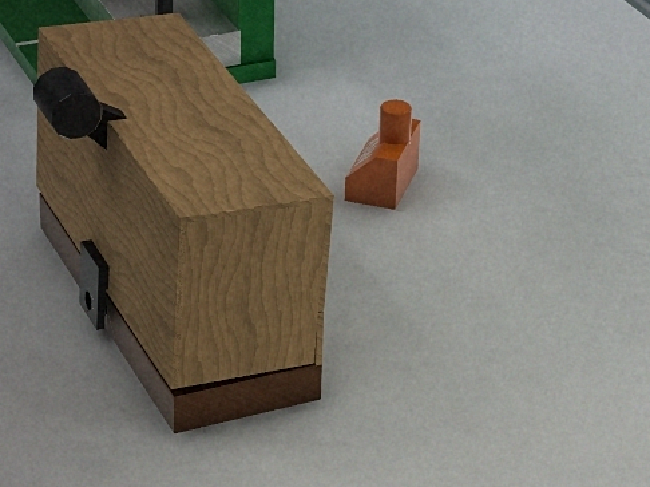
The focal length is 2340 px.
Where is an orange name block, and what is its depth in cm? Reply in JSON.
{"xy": [397, 166], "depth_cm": 104.6}
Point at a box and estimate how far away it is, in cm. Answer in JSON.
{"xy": [127, 115], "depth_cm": 91.5}
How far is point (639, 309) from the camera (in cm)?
100.4
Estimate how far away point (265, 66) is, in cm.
115.0
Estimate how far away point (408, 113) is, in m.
1.05
